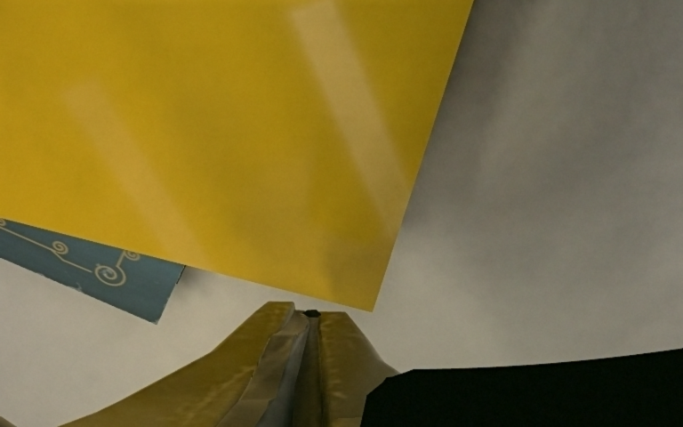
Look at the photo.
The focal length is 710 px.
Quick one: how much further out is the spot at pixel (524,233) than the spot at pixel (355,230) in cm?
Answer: ~2.9cm
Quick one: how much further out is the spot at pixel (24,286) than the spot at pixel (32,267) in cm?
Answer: ~2.9cm
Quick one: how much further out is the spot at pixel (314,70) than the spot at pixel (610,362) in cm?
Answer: ~9.5cm
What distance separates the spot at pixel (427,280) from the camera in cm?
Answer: ~17.2cm
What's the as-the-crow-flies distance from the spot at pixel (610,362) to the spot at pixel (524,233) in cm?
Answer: ~14.6cm
